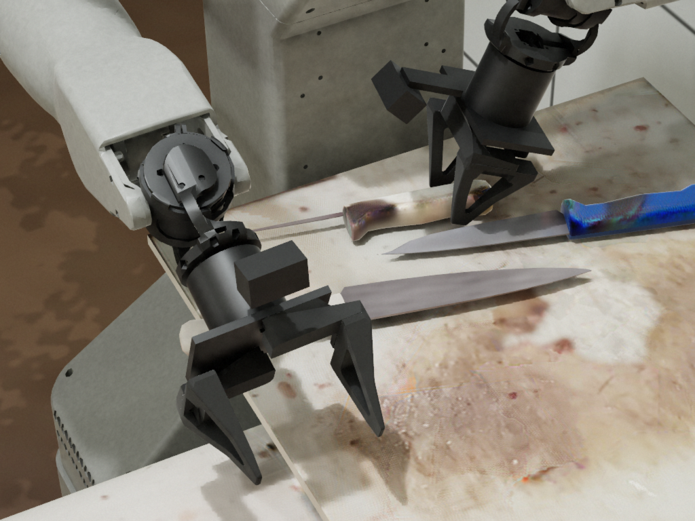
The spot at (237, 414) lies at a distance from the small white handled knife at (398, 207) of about 0.60 m.
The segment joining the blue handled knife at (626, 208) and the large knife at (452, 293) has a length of 0.17 m.
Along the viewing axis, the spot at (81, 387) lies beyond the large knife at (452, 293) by 0.67 m.
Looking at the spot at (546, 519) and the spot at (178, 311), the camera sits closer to the spot at (546, 519).
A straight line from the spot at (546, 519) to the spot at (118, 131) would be 0.41 m long.
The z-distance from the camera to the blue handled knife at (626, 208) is 1.48 m.
